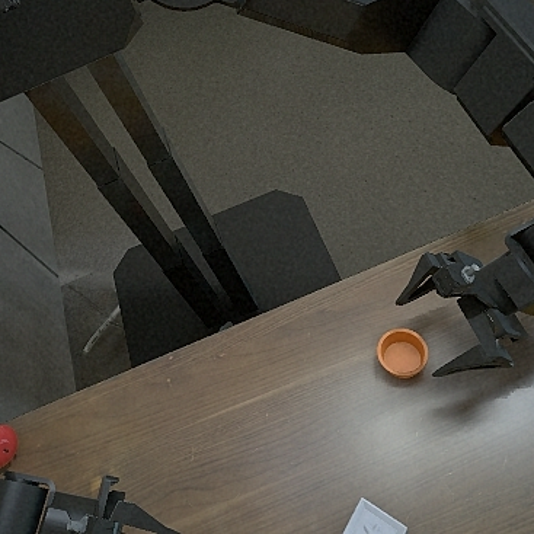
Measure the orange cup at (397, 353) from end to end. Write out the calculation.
True size ≈ 6.0 cm
Endpoints: (377, 353), (427, 353)
Apparent size = 427 − 377 = 50 px
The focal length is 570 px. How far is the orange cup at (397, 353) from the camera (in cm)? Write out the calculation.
Depth = focal length × true size / apparent size = 570 × 6.0 / 50 = 68.4 cm
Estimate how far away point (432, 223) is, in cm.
177.0
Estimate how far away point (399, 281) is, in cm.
79.5
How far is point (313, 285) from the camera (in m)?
1.500
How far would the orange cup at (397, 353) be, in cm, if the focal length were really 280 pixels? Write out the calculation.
Depth = focal length × true size / apparent size = 280 × 6.0 / 50 = 33.6 cm
